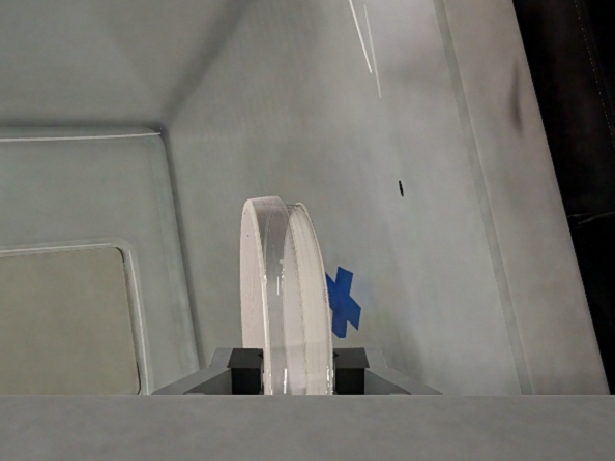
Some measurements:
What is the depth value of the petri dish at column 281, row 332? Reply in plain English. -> Somewhere near 156 mm.
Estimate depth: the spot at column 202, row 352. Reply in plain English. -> It's roughly 367 mm from the lens.
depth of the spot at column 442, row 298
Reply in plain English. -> 160 mm from the camera.
